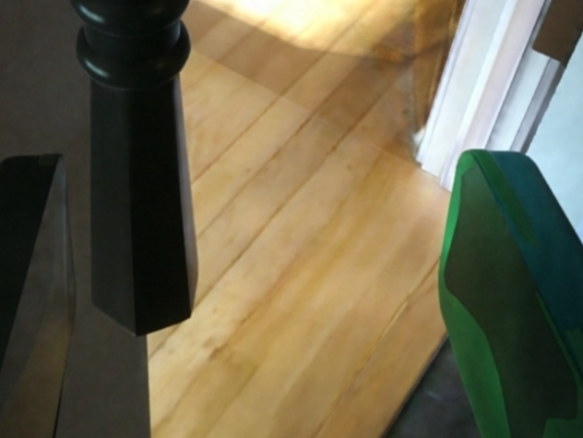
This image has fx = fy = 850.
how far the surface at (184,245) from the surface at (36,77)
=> roughly 7.0 cm
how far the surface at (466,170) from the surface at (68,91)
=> roughly 13.2 cm
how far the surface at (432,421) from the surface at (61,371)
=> roughly 103.3 cm
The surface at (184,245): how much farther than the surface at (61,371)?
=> That's about 5.2 cm.
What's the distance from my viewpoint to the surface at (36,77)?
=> Around 18.3 cm.
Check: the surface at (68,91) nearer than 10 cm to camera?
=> no
